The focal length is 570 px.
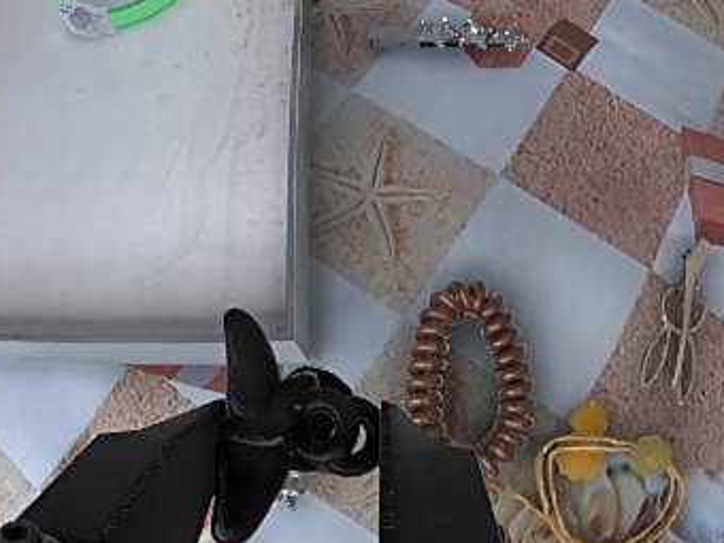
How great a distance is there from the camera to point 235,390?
0.328ft

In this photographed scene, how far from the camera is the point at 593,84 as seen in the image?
22.0 cm

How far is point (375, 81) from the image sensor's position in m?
0.22

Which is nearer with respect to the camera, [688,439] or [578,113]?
[688,439]

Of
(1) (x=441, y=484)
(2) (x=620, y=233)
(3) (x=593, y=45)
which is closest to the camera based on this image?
(1) (x=441, y=484)

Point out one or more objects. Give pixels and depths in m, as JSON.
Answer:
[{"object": "silver star hair clip", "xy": [486, 37], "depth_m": 0.220}, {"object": "grey green tray", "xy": [99, 152], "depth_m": 0.211}, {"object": "yellow hair tie", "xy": [584, 443], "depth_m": 0.172}, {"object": "brown coil hair tie", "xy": [471, 301], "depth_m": 0.181}, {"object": "green bangle", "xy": [77, 18], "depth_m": 0.218}]

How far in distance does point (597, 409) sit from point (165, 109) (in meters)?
0.20

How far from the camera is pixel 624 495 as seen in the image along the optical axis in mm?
171

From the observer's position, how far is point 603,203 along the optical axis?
0.670 feet

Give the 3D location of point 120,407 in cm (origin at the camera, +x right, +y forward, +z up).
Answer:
(-8.4, 18.4, -4.8)

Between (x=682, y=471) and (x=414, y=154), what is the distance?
0.15m

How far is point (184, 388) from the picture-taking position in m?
0.19

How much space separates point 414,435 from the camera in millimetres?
87

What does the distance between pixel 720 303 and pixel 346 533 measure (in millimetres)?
159

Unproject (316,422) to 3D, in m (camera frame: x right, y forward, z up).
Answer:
(-0.009, 0.104, -0.028)

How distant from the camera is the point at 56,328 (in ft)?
0.62

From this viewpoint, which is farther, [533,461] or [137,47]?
[137,47]

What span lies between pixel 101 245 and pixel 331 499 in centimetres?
12.2
